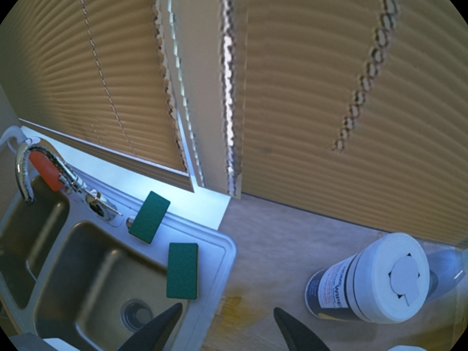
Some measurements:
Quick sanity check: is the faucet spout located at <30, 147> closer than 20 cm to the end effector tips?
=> no
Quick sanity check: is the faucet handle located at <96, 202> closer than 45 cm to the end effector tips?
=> yes
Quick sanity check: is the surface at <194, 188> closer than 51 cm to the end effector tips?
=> yes
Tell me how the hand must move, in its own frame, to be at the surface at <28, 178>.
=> 41.3 cm to the left, 12.5 cm up and 6.6 cm forward
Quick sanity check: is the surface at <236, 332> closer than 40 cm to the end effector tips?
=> yes
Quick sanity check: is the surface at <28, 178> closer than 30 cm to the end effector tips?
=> no
